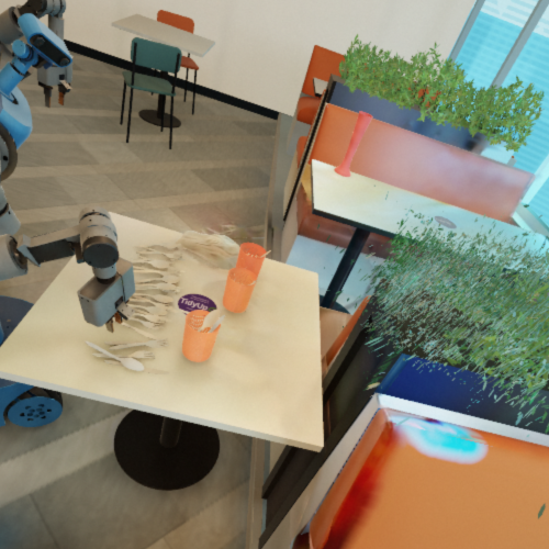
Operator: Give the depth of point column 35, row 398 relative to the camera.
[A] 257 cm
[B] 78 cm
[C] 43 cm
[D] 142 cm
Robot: [D] 142 cm
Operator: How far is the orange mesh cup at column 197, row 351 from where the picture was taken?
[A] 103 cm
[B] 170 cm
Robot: [A] 103 cm
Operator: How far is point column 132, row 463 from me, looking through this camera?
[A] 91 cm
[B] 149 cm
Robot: [B] 149 cm
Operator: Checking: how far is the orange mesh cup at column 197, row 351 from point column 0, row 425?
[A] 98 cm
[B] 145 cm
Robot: [A] 98 cm
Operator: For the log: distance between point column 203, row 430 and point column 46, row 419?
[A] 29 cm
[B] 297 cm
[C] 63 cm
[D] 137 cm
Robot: [C] 63 cm
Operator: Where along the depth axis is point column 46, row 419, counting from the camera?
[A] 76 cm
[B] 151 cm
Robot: [B] 151 cm
